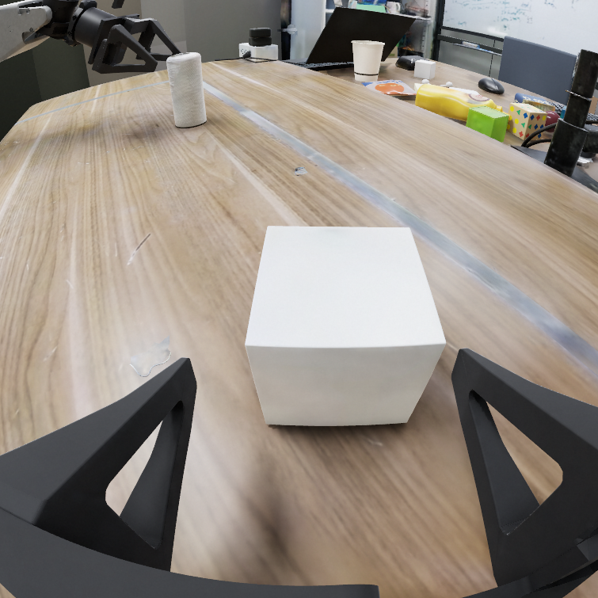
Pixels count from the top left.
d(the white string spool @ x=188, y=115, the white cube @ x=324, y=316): 423 millimeters
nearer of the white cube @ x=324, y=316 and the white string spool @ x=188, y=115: the white cube
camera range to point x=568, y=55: 963 millimeters
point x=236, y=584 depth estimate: 37 millimeters
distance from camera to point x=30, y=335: 191 millimeters
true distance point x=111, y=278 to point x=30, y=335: 73 millimeters
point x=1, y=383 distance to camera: 164 millimeters
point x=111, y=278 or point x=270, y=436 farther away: point x=111, y=278
